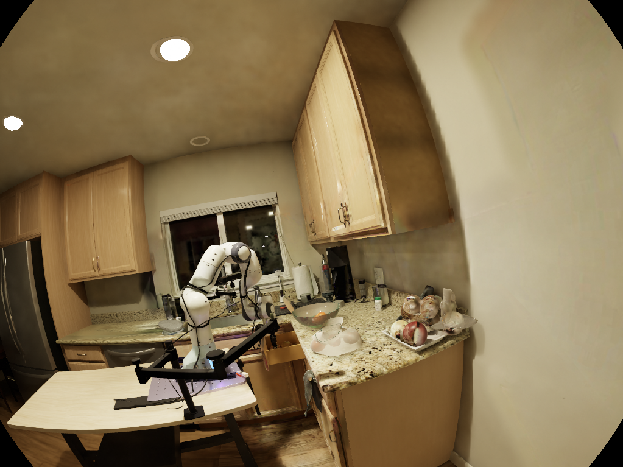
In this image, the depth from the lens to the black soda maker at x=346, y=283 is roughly 1.81 meters.
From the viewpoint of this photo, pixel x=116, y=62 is 0.76 meters away.
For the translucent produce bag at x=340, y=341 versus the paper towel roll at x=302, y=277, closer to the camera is the translucent produce bag.
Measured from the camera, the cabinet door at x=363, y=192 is 1.01 meters away.
